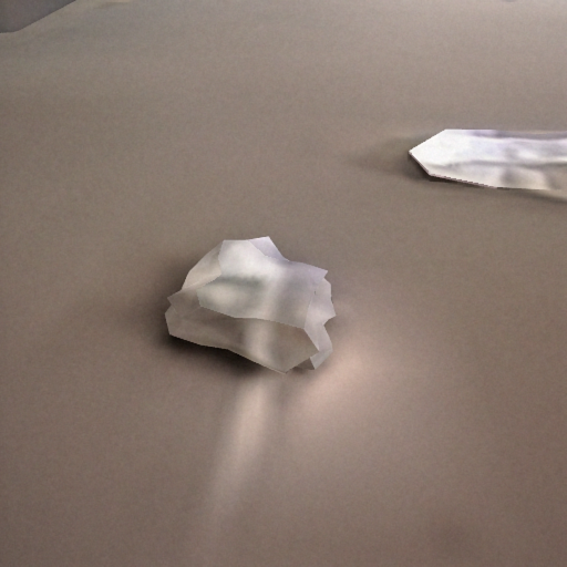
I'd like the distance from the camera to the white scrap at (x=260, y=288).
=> About 5.7 inches
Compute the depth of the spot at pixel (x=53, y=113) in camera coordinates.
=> About 11.2 inches
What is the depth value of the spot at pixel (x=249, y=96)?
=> About 12.5 inches
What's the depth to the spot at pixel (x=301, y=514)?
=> About 4.2 inches
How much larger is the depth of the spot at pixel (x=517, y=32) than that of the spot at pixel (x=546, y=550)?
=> About 15.3 inches
